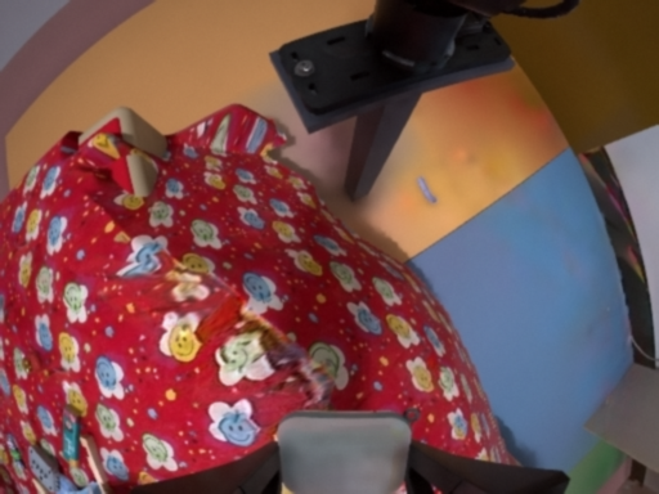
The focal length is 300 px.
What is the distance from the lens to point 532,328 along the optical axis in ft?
2.272

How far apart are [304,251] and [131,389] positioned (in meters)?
0.219

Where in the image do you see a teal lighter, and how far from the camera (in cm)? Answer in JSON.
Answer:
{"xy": [70, 443], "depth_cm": 17.3}

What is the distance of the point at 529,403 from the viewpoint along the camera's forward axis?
0.687 metres

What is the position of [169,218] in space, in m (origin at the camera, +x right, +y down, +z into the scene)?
(-0.159, -0.029, 0.265)

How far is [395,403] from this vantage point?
0.741 ft

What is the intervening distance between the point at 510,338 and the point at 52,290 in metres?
0.937

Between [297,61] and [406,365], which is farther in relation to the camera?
[406,365]

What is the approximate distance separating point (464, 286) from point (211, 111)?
0.782m

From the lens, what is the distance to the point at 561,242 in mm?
705

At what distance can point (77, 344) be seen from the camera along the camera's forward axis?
192mm

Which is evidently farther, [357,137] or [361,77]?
[357,137]

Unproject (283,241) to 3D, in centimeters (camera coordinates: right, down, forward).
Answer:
(-5.1, -0.6, 33.0)

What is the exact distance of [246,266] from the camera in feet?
0.842

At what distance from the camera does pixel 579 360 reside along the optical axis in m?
0.699

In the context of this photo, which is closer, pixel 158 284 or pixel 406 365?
pixel 158 284

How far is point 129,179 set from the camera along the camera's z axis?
0.262 m

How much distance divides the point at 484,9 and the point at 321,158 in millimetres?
595
